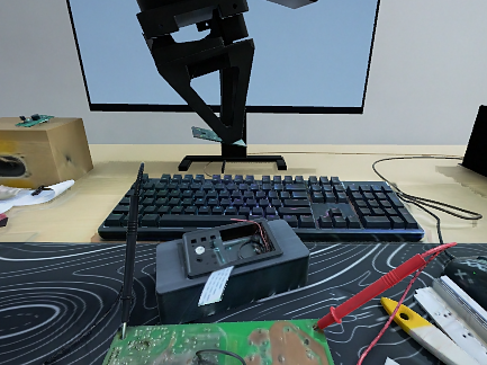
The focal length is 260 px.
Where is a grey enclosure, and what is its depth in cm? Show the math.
Position in the image: (269, 266)
Endpoints: (155, 287), (301, 242)
Size in the image = √((301 − 155)² + (287 − 242)²) = 153 px
Actual size ≈ 14.9 cm
Depth = focal length × actual size ÷ size in the image = 260 × 14.9 ÷ 153 = 25.3 cm
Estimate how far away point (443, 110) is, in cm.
135.5
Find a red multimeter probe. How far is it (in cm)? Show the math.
Position in the image: (413, 265)
Endpoints: (314, 329), (421, 255)
Size in the image = √((421 − 314)² + (329 − 255)²) = 130 px
Actual size ≈ 9.2 cm
Depth = focal length × actual size ÷ size in the image = 260 × 9.2 ÷ 130 = 18.4 cm
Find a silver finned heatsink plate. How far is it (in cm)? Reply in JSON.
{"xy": [454, 325], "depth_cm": 24.1}
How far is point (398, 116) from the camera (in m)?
1.348
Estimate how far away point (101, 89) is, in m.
0.495
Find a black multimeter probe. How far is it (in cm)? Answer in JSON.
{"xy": [128, 272], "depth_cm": 18.4}
